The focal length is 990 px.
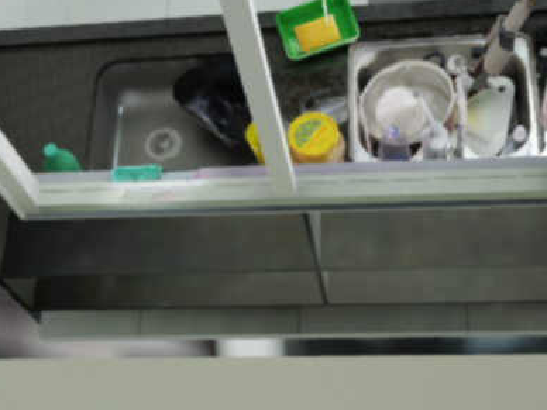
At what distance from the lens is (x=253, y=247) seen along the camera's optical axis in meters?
3.046

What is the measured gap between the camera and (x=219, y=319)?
3.424 m

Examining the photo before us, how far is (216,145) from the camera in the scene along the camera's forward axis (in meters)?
2.884

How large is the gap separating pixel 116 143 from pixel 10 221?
536 mm

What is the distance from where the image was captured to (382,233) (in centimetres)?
301.1

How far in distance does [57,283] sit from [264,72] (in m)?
1.808

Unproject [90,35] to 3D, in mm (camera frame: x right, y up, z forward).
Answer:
(-534, 495, 2882)

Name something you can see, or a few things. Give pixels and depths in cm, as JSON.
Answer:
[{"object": "green plastic tray", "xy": [296, 14], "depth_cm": 278.8}]

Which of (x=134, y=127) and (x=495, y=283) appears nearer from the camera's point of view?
(x=134, y=127)

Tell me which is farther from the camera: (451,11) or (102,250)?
(102,250)

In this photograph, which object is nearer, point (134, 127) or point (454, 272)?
point (134, 127)

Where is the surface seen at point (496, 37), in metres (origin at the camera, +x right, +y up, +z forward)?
(0.567, 0.427, 2.550)

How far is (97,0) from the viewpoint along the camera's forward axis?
4129 mm

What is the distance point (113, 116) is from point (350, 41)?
0.744 meters

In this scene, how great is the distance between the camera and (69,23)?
3.943 meters

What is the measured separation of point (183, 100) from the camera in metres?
2.794

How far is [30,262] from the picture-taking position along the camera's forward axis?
312.3cm

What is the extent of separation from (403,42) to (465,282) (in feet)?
2.837
